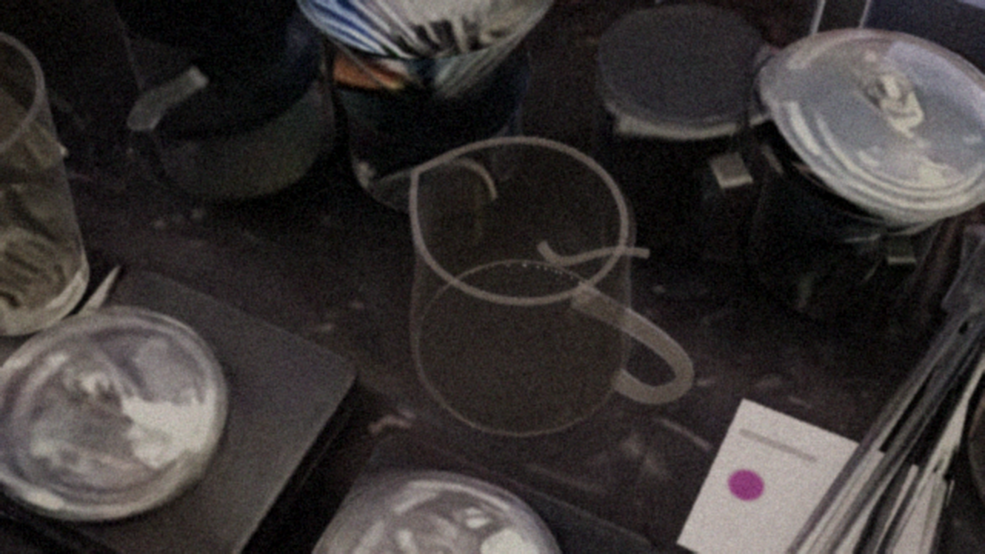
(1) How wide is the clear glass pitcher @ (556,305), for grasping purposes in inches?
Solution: 4.3 inches, roughly.
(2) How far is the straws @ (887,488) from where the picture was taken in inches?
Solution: Around 21.0 inches.
